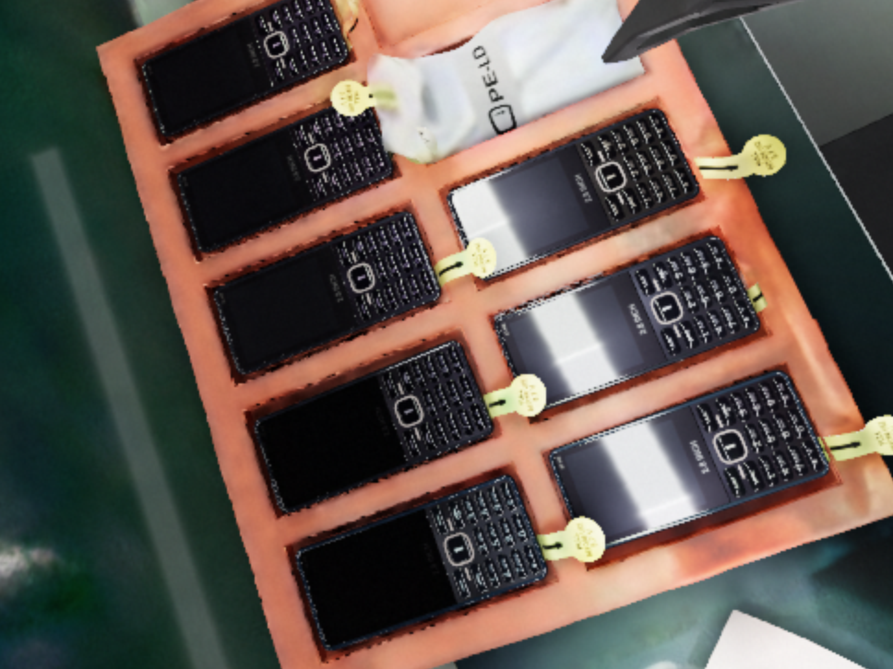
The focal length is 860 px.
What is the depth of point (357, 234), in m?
0.490
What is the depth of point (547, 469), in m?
0.445
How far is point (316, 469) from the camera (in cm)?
47.0
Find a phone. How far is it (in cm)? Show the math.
Pixel: (412, 559)
Opposite edges: (431, 499), (468, 606)
Span in the image = √((468 − 431)² + (606 − 499)²) = 113 px
Actual span ≈ 5.6 cm
Depth = focal length × actual span / span in the image = 860 × 5.6 / 113 = 42.6 cm
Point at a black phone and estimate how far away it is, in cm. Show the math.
Pixel: (633, 472)
Opposite edges: (566, 505), (807, 419)
Span in the image = √((807 − 566)² + (505 − 419)²) = 256 px
Actual span ≈ 12.6 cm
Depth = focal length × actual span / span in the image = 860 × 12.6 / 256 = 42.3 cm
